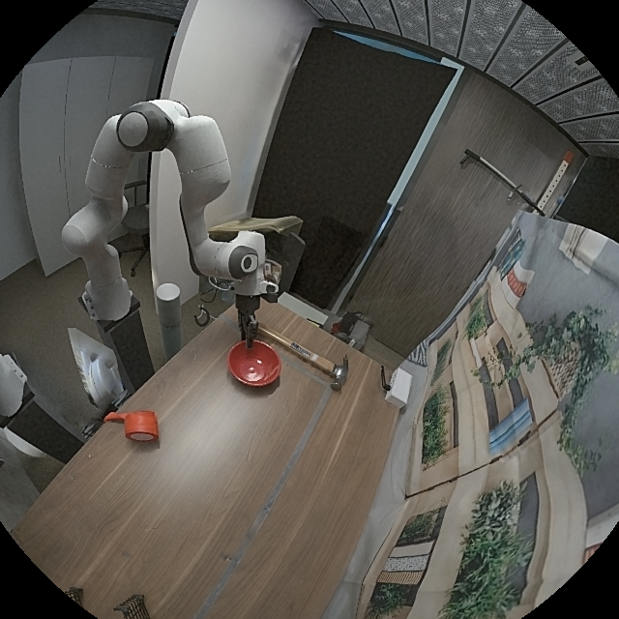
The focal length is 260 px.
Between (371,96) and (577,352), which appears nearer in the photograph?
(577,352)

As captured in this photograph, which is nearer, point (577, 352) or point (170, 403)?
point (577, 352)

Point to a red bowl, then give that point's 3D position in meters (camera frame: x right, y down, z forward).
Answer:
(258, 368), at (-0.161, 0.186, 0.797)

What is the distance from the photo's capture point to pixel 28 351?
42.24 inches

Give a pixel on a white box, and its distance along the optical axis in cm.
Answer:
(393, 396), 82.8 cm

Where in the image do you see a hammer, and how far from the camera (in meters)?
(338, 372), 0.847 meters

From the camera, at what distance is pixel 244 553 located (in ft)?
1.298

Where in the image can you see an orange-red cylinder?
(141, 429)

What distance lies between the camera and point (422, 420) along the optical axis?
2.137ft

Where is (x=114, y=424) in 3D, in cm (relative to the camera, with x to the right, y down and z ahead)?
(-51.6, 30.4, 50.0)

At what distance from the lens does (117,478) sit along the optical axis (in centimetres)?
40.9

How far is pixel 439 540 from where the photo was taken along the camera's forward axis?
0.274 m

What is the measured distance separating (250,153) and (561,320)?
198.9 cm

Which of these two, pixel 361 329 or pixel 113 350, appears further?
pixel 361 329

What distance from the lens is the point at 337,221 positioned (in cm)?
192.9

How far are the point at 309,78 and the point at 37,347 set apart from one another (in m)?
2.839

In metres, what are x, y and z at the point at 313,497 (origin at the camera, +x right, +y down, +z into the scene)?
(0.011, 0.494, 0.554)

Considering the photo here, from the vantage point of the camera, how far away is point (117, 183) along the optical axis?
17.09 inches

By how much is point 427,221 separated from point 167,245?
70.60 inches

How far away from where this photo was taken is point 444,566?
0.211m

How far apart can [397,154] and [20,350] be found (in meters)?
3.108
